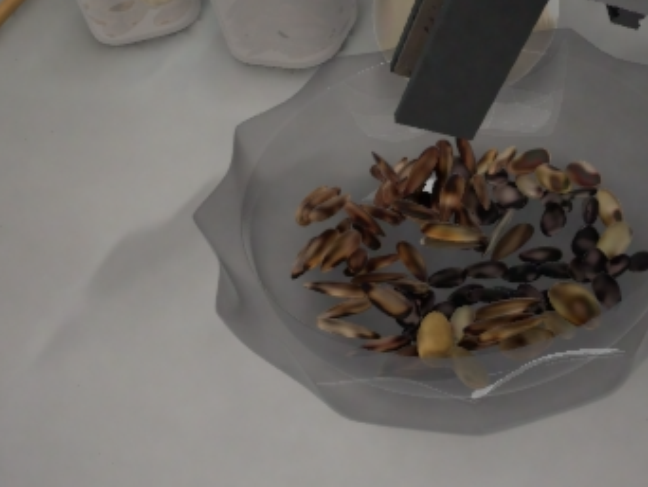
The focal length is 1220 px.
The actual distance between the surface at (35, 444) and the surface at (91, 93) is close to 20.4 cm.
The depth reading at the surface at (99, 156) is 54.7 cm.
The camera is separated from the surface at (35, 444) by 43.7 cm.
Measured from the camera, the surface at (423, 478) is 39.7 cm away.
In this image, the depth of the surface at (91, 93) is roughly 58.2 cm.
